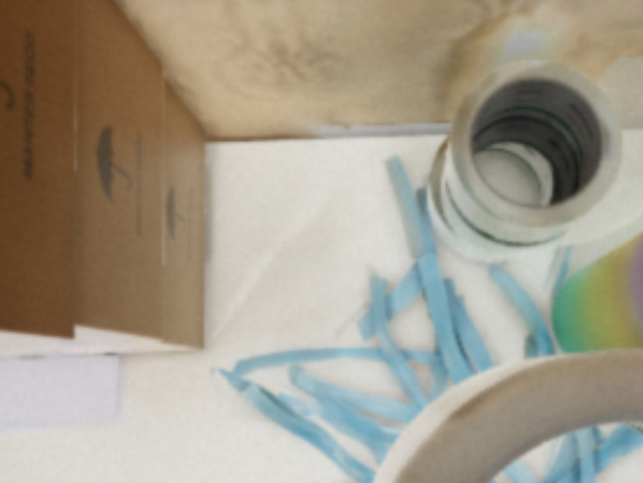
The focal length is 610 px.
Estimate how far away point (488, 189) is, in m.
0.378
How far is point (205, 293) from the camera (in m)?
0.516
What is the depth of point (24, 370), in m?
0.509
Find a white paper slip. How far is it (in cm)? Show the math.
Position in the image: (98, 375)
Endpoints: (52, 357), (52, 422)
Size in pixels = 422 - 357 = 65 px
True size ≈ 5.3 cm
Distance = focal length × true size / size in pixels = 610 × 5.3 / 65 = 49.7 cm
